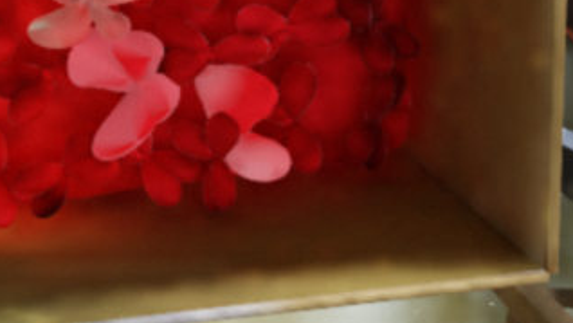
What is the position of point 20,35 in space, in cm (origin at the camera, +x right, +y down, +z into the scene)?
(-26.9, -12.7, 73.6)

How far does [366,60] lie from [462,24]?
0.09m

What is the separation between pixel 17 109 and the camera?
0.67 meters

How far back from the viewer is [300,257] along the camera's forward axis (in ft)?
1.99

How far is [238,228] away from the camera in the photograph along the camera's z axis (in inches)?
27.04

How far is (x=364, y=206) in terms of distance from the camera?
716 mm

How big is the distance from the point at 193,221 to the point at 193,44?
0.17 meters

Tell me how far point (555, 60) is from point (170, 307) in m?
0.31

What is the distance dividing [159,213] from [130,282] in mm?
174

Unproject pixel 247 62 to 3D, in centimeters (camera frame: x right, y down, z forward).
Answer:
(-3.8, -9.1, 69.7)

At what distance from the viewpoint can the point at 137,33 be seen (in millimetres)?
657

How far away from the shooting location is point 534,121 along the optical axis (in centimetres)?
53.8

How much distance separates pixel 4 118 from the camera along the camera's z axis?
2.461 feet

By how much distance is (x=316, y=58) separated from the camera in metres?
0.78
